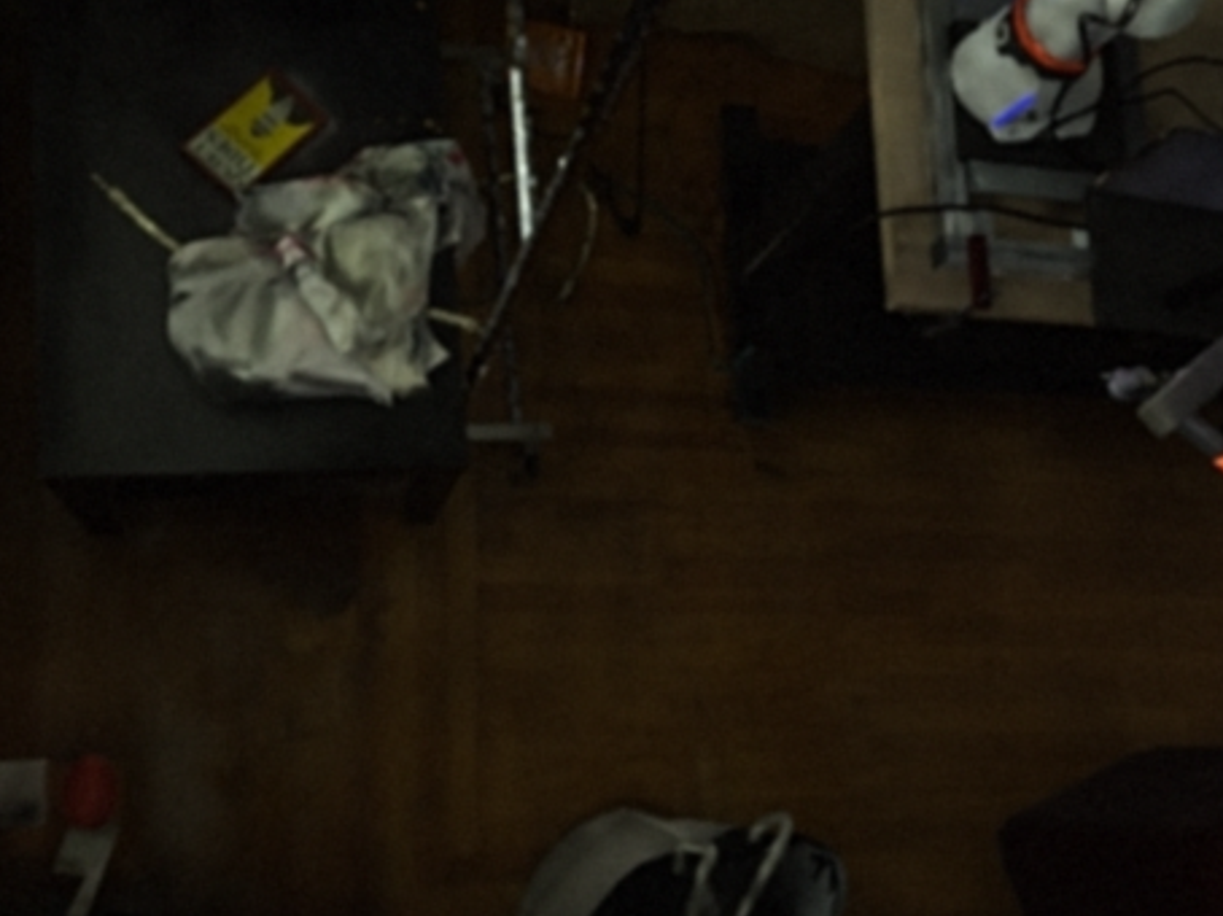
How wide is the yellow book at (238, 136), so I know how far to open the claw? A rough figure will do. Answer: approximately 0.1m
Depth reading at the yellow book at (238, 136)? A rough figure will do. Answer: approximately 1.7m
